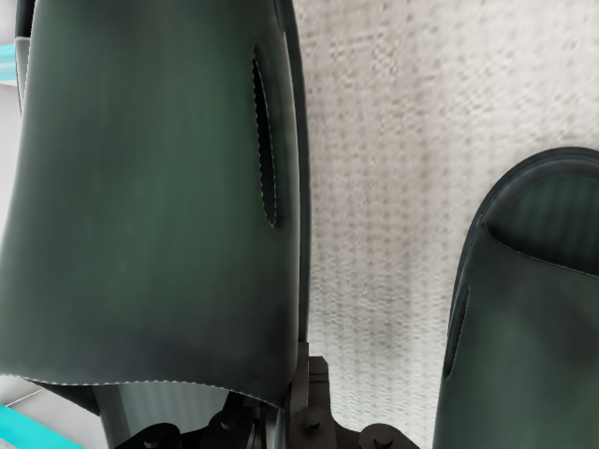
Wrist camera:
the spot at pixel (33, 208) depth (from camera) (centimetres): 10.2
the spot at pixel (508, 158) observed depth (centimetres): 19.9
estimated depth of the spot at pixel (512, 47) (centimetres): 18.6
the spot at pixel (14, 159) camera distance (centimetres): 36.2
distance from camera to the spot at pixel (79, 391) (centimetres): 17.1
farther target (the spot at pixel (79, 274), the spot at pixel (446, 127)): spot at pixel (446, 127)
the spot at pixel (508, 158)–the spot at pixel (79, 391) distance (centimetres): 23.9
3D dist the spot at pixel (512, 47) to the spot at pixel (446, 127) (centimetres): 4.9
